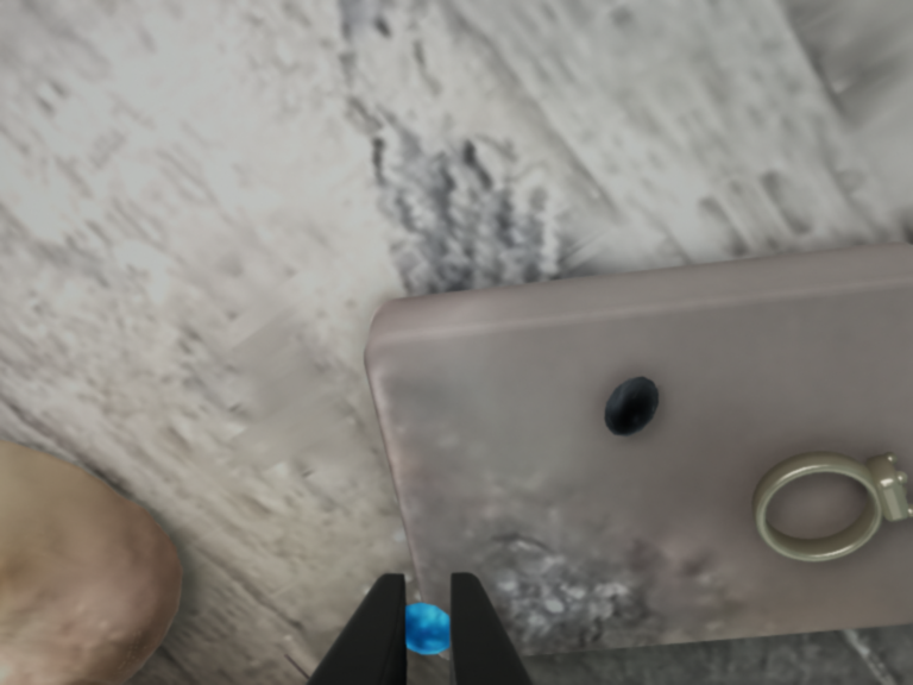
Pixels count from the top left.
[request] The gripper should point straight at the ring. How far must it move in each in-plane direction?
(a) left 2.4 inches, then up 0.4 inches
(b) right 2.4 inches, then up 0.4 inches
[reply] (b) right 2.4 inches, then up 0.4 inches
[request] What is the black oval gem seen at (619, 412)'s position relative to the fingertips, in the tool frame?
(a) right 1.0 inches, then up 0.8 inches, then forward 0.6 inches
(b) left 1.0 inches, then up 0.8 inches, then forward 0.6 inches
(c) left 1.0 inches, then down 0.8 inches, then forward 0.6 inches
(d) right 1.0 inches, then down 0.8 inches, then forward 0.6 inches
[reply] (a) right 1.0 inches, then up 0.8 inches, then forward 0.6 inches
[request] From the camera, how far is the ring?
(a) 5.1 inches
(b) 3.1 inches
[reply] (a) 5.1 inches
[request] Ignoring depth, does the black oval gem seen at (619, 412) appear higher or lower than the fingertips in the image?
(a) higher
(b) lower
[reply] (a) higher
